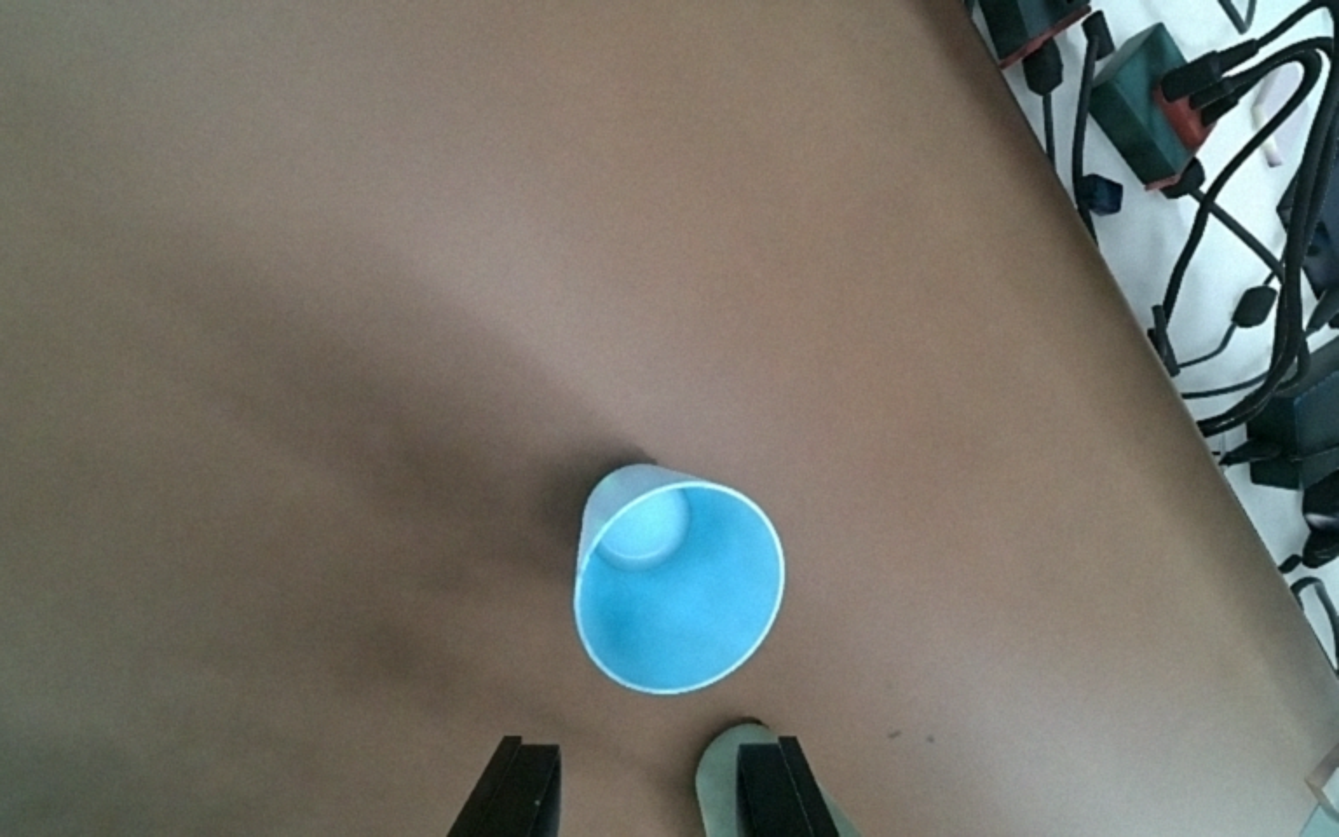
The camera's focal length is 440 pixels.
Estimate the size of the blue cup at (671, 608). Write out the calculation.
Real size ≈ 7.8 cm
Edge pixels: (655, 694), (698, 478)
Size in pixels = √((698 - 655)² + (694 - 478)²) = 220 px
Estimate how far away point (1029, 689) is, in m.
0.338
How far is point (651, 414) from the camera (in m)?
0.232
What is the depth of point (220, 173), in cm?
17.4
